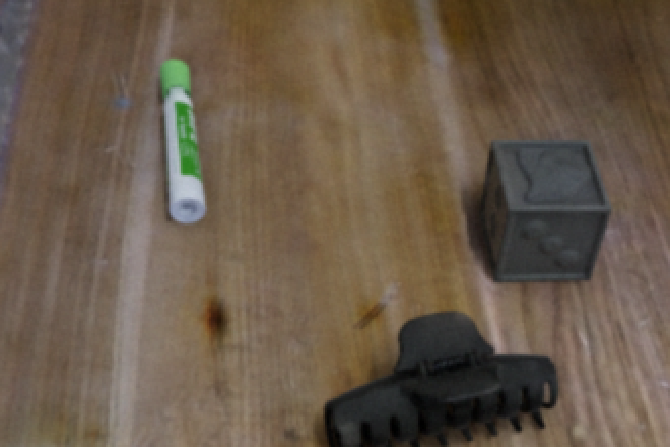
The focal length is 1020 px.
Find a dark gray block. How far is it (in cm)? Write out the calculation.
Pixel: (532, 206)
Edges: (545, 140), (545, 281)
Size in pixels = 281 - 140 = 141 px
Physical size ≈ 7.4 cm
Depth = focal length · physical size / size in pixels = 1020 · 7.4 / 141 = 53.5 cm
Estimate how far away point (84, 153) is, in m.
0.561
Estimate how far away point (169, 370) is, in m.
0.473
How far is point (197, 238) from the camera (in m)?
0.531
